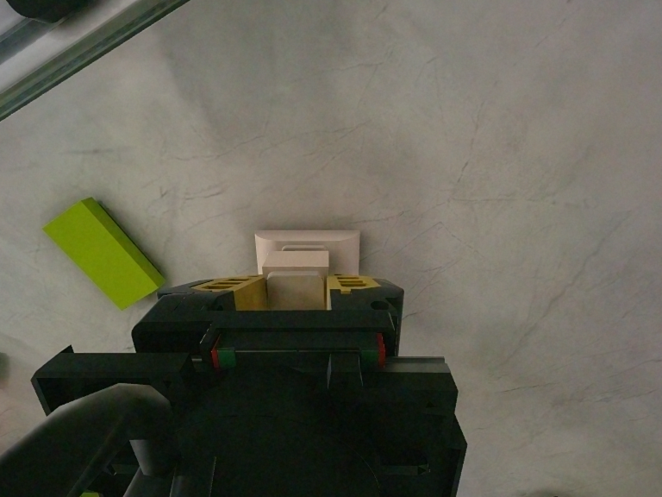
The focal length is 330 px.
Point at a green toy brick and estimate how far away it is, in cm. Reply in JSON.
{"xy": [109, 271], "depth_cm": 19.9}
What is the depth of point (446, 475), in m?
0.093
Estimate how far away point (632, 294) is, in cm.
21.9
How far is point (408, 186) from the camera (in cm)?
19.4
